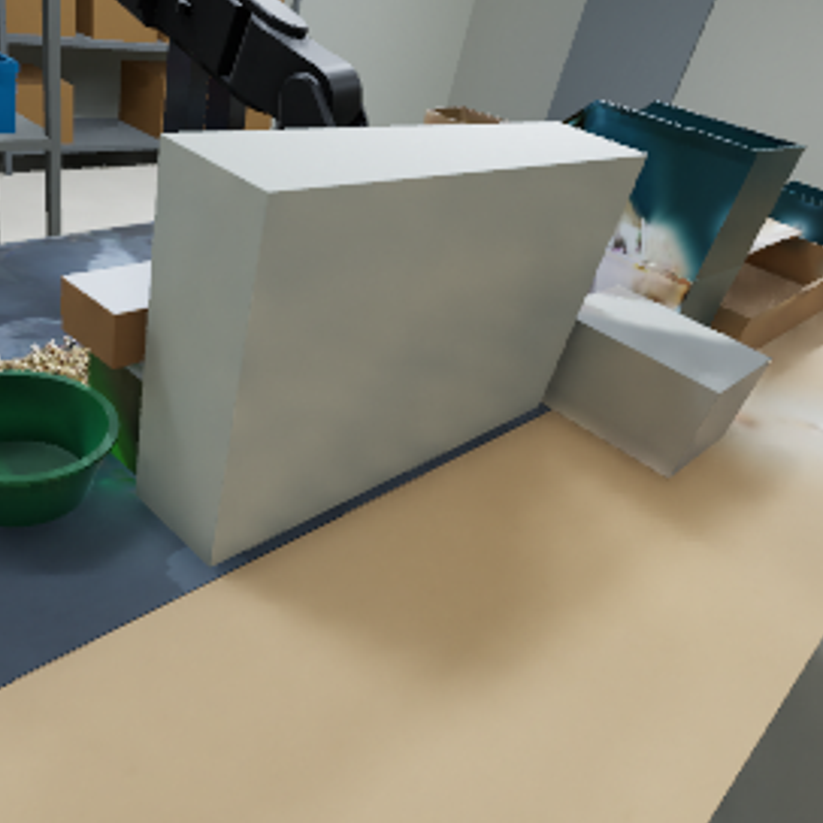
How wide is the pale carton at (664, 370), so I know how far to open the claw? Give it in cm. Roughly is fine. Answer in a sentence. -> The span of the pale carton at (664, 370) from edge to edge is 16 centimeters.
Which one's nearer, the teal bin at (809, 210) or the pale carton at (664, 370)? Answer in a sentence. -> From the camera's viewpoint, the closer of the teal bin at (809, 210) and the pale carton at (664, 370) is the pale carton.
How far away from the viewer does the white-topped brown block at (110, 334) sit? Give it in cm. Roughly is fine. Answer in a sentence. -> The camera is separated from the white-topped brown block at (110, 334) by 40 centimeters.
What distance is there between the pale carton at (664, 370) and the teal bin at (809, 210)? Give it in cm. Roughly is fine. Answer in a sentence. -> distance from the pale carton at (664, 370) to the teal bin at (809, 210) is roughly 76 centimeters
